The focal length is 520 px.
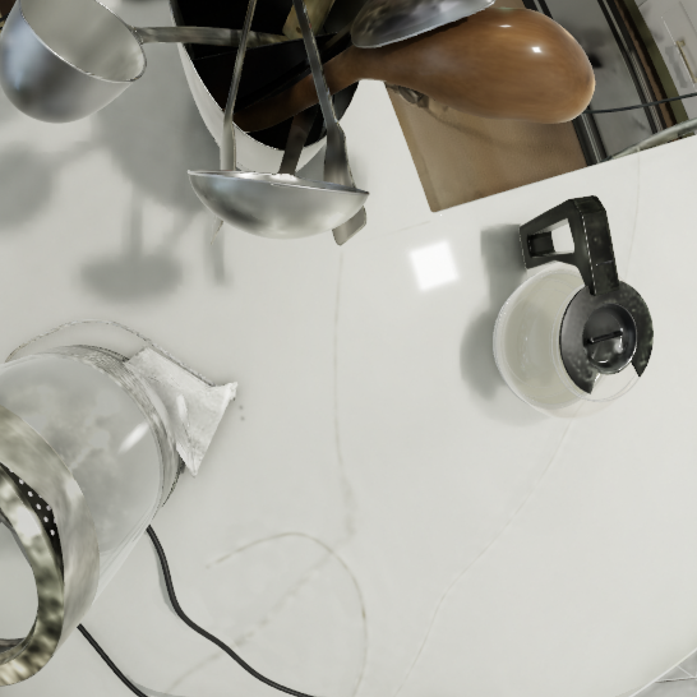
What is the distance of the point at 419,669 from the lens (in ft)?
1.464

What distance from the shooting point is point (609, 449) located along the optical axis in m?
0.467

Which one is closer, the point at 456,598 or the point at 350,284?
the point at 350,284

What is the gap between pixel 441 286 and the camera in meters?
0.425

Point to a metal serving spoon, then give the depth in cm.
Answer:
[397,3], 21.1 cm

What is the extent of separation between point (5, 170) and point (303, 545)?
1.316ft

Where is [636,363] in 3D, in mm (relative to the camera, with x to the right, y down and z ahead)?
(214, 19, 352)

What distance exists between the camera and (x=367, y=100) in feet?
1.327

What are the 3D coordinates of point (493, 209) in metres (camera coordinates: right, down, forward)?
(0.127, -0.116, 0.430)

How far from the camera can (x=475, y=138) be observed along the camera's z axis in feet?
4.514

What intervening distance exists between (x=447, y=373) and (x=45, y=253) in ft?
1.126

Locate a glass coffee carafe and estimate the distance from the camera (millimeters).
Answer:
[576, 304], 341 millimeters

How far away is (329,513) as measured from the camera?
420 mm

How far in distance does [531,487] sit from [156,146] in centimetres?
43.9

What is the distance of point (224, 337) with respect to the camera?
1.300ft

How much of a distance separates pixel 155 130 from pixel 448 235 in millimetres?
259

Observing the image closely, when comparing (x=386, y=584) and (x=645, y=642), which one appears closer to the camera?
(x=386, y=584)

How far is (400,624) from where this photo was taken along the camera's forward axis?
439 mm

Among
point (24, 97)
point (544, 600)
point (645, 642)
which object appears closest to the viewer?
point (24, 97)
